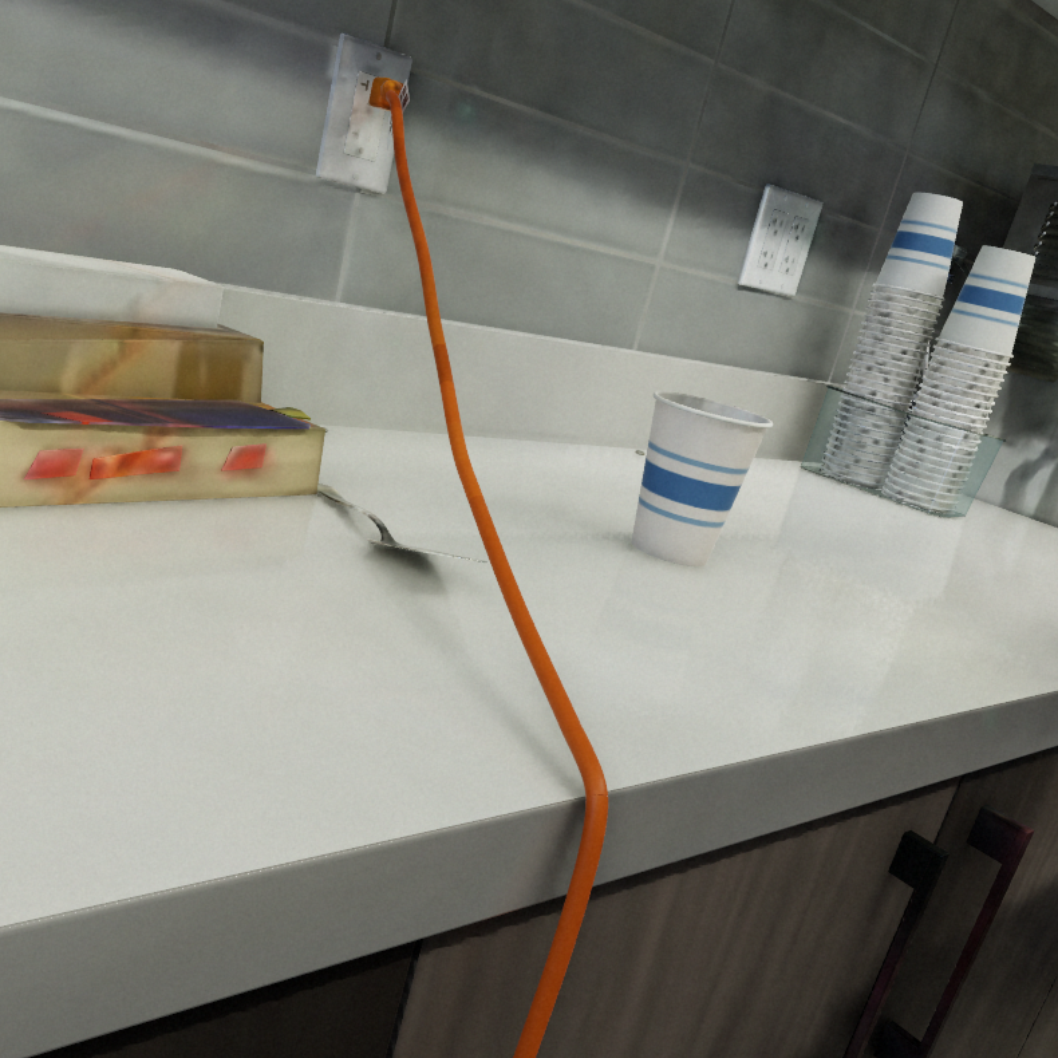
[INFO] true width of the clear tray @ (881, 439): 107 millimetres
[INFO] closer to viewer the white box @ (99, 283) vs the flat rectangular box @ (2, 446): The flat rectangular box
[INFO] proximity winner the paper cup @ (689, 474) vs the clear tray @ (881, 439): The paper cup
